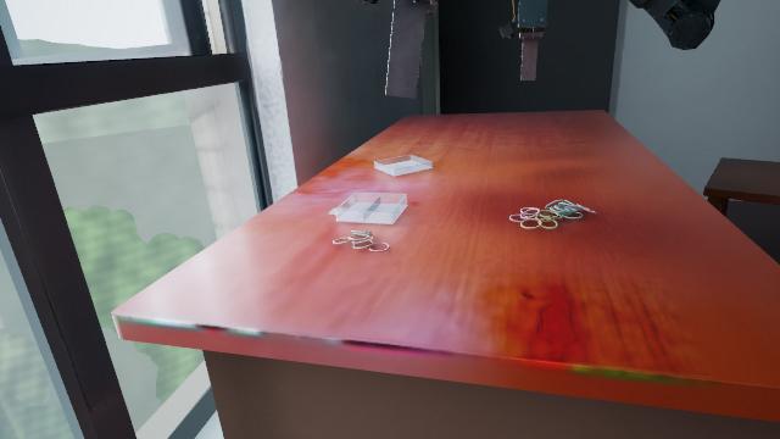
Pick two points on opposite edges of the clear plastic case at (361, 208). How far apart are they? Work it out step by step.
Actual size ≈ 7.9 cm
Endpoints: (336, 208), (405, 208)
Apparent size = 405 − 336 = 69 px
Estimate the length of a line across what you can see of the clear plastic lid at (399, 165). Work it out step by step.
Actual size ≈ 8.0 cm
Endpoints: (379, 169), (430, 160)
Apparent size = √((430 − 379)² + (169 − 160)²) = 52 px
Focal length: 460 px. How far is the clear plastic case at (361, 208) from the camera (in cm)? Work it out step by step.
Depth = focal length × actual size / apparent size = 460 × 7.9 / 69 = 52.7 cm
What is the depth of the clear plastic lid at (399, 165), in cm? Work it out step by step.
Depth = focal length × actual size / apparent size = 460 × 8.0 / 52 = 70.8 cm
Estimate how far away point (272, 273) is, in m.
0.398
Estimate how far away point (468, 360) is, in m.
0.281
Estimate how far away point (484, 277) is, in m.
0.368
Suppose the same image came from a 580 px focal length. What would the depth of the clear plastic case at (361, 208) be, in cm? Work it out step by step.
Depth = focal length × actual size / apparent size = 580 × 7.9 / 69 = 66.4 cm
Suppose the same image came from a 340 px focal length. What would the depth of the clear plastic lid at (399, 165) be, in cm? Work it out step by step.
Depth = focal length × actual size / apparent size = 340 × 8.0 / 52 = 52.3 cm
